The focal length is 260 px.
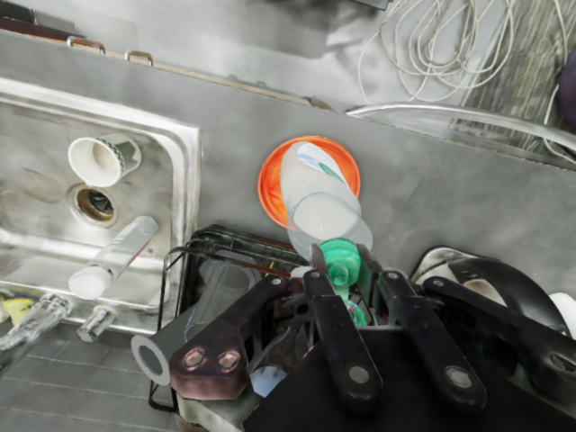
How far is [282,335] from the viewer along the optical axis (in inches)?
4.58

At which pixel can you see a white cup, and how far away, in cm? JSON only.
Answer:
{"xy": [91, 154], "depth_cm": 47.7}

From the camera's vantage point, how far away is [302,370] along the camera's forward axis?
0.250ft

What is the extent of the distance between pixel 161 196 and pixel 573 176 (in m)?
0.73

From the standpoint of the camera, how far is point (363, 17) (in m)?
1.00

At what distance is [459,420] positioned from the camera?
0.200 ft

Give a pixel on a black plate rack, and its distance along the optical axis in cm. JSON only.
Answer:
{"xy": [247, 265], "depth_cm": 33.3}

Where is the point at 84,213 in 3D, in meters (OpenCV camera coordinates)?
(-0.487, -0.005, 0.613)

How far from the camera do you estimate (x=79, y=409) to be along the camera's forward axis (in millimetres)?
497

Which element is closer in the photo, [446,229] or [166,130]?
[166,130]

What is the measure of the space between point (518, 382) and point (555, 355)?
0.050 ft

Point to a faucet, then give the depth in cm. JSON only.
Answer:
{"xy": [31, 328], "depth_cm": 47.0}

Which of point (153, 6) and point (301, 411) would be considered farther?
point (153, 6)

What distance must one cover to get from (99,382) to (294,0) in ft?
4.35

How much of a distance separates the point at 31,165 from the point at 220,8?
883mm

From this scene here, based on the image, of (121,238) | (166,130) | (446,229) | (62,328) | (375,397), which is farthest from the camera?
(62,328)

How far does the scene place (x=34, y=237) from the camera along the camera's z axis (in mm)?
612

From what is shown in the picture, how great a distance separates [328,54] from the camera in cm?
105.9

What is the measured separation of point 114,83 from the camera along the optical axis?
1.144ft

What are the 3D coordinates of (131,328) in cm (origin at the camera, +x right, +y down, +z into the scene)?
(-34.8, 25.2, 57.2)
